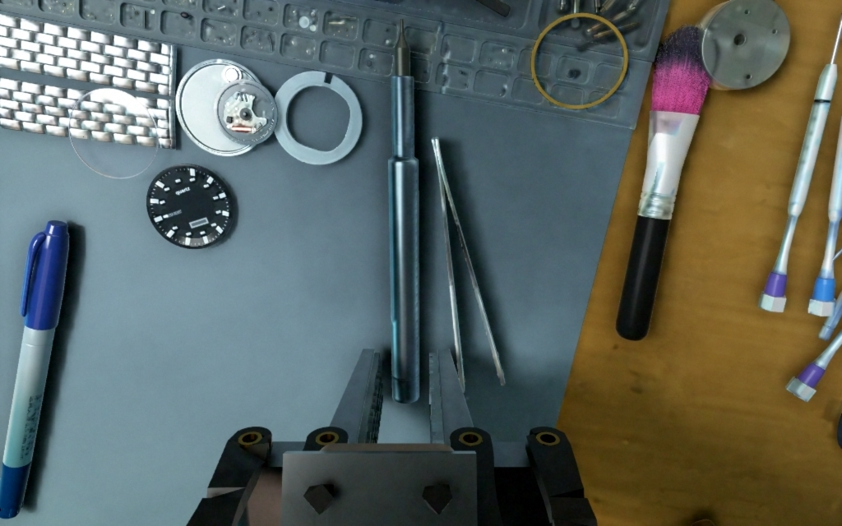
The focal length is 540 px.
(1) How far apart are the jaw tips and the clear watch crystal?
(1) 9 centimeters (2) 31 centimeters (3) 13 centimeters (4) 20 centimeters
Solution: (3) 13 centimeters
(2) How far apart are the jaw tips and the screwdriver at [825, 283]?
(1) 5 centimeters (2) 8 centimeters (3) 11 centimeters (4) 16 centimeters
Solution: (4) 16 centimeters
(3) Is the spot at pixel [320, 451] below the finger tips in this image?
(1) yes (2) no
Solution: (1) yes
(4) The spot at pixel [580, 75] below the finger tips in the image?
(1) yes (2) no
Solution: (2) no
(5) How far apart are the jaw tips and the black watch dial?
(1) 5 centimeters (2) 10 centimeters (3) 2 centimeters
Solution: (2) 10 centimeters
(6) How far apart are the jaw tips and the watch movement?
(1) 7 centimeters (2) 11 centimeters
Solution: (2) 11 centimeters
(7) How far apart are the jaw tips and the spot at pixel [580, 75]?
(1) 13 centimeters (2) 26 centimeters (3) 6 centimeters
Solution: (1) 13 centimeters
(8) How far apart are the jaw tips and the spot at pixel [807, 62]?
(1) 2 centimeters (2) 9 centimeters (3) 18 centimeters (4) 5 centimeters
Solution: (3) 18 centimeters
